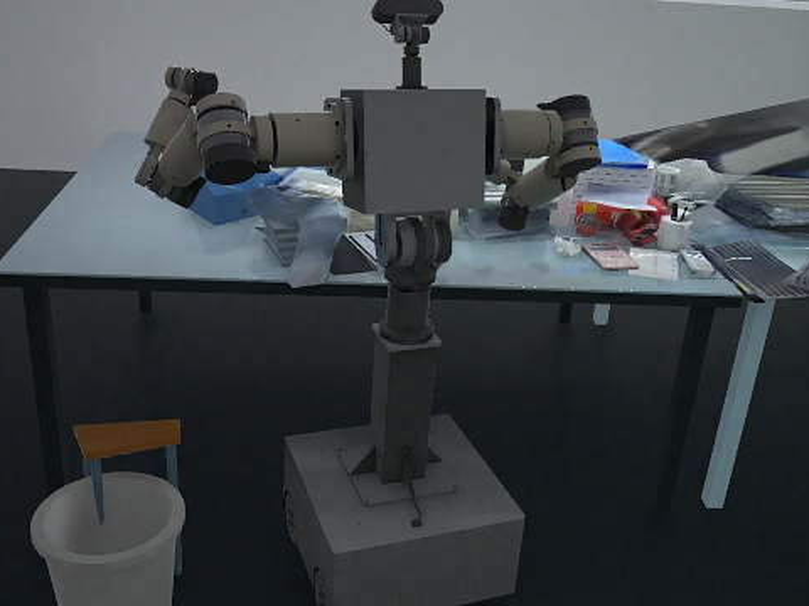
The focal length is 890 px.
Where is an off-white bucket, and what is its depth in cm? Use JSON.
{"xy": [133, 512], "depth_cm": 220.6}
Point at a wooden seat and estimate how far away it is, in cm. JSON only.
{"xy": [117, 441], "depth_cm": 215.5}
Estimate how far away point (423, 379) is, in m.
2.180
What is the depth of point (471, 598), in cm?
225.0
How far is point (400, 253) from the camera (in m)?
2.116
